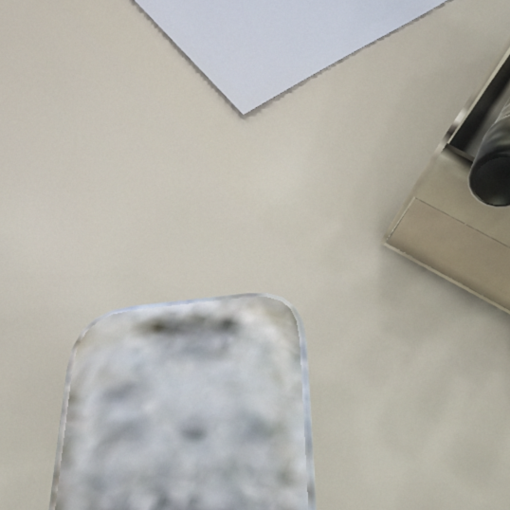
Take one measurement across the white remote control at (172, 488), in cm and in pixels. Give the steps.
Real span ~ 5.0 cm
Edges: (51, 488), (315, 488)
Apparent span = 315 - 51 = 264 px
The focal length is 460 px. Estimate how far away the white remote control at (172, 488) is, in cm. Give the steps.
Distance = focal length * real span / apparent span = 460 * 5.0 / 264 = 8.7 cm
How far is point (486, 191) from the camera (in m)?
0.143
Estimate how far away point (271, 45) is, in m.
0.272
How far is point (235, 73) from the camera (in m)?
0.262
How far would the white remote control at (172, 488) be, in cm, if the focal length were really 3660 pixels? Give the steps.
Distance = focal length * real span / apparent span = 3660 * 5.0 / 264 = 69.3 cm
